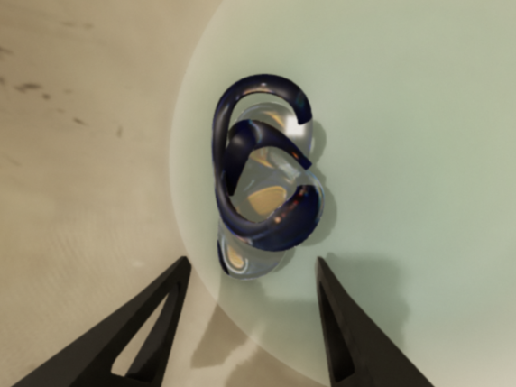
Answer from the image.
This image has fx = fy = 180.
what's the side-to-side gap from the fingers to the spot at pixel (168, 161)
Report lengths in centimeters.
left 7.0 centimeters
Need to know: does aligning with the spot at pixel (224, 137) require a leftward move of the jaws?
yes
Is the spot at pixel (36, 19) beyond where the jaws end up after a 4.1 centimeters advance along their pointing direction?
yes
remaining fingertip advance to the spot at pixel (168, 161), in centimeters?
6.1 centimeters
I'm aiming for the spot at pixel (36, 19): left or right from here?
left
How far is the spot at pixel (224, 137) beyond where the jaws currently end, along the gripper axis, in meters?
0.039 meters
